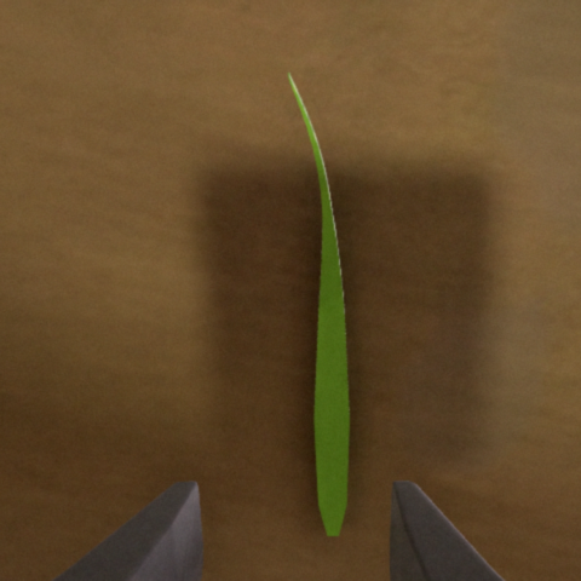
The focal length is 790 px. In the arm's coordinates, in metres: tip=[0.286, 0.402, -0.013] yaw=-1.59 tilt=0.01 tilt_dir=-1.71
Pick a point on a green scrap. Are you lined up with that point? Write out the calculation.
Green scrap: pixel (326, 426)
Going straight down, the gripper lands at: (302, 415)
Offset right in the image ≈ 0.004 m
Offset up in the image ≈ -0.001 m
Image right, in the arm's axes = (cos(yaw), sin(yaw)) = (cos(-1.59), sin(-1.59)) = (-0.019, -1.000)
Image up, in the arm's axes = (-sin(yaw), cos(yaw)) = (1.000, -0.019)
Move = offset right · image right + offset up · image up = 0.004 · (-0.019, -1.000) + (-0.001) · (1.000, -0.019) = (-0.001, -0.004) m
Goal = tip + move = (0.286, 0.402) + (-0.001, -0.004) = (0.285, 0.398) m
Distance to move = √((-0.001)² + (-0.004)²) = 0.004 m
Lined up (within 0.02 m)? 0.004 < 0.02, so yes
